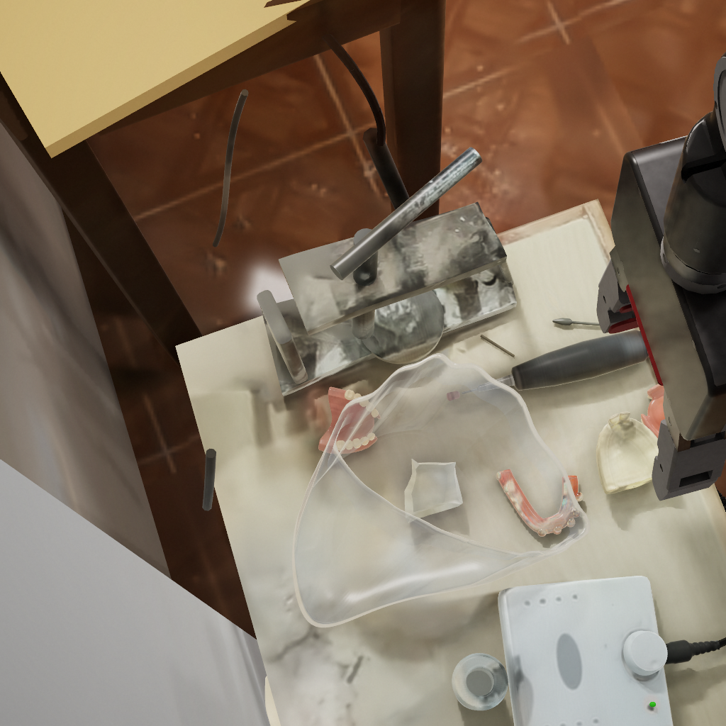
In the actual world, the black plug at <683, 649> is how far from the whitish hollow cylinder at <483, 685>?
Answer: Roughly 15.4 cm
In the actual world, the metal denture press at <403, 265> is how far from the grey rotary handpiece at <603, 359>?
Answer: Roughly 19.2 cm
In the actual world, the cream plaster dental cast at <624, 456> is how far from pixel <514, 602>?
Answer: Roughly 16.5 cm
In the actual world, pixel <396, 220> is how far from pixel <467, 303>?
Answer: Roughly 18.1 cm
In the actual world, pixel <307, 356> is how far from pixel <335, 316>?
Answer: Roughly 11.8 cm
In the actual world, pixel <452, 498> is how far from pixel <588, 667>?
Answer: Roughly 17.5 cm
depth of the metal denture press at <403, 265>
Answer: Roughly 105.6 cm
